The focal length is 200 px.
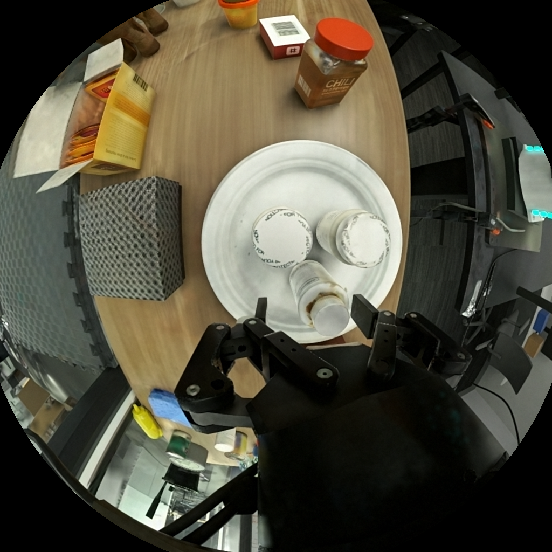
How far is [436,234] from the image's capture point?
1.262 meters

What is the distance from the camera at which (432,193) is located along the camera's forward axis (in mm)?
406

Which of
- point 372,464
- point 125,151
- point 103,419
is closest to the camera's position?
point 372,464

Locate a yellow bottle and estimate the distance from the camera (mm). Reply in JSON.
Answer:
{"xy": [149, 428], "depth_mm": 294}

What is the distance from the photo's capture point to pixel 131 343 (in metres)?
0.257

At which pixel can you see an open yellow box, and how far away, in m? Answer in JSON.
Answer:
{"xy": [116, 144], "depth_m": 0.127}

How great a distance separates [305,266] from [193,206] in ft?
0.449

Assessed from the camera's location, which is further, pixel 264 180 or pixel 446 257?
pixel 446 257

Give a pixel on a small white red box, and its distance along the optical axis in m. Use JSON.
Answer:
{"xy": [278, 47], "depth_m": 0.123}

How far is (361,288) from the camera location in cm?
22.7

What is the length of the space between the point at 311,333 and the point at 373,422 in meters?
0.204

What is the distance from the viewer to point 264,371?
101 mm

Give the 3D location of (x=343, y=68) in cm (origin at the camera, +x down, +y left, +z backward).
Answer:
(-16.3, -5.3, -9.4)

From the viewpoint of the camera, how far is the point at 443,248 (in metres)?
1.295

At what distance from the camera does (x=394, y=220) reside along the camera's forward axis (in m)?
0.189

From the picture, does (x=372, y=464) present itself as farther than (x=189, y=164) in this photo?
No

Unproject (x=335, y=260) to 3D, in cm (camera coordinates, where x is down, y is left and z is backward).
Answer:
(-1.8, -6.6, -22.0)

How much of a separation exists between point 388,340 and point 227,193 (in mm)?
178

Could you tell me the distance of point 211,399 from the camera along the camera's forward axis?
0.062m

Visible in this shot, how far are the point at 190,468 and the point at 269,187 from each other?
25.17 inches
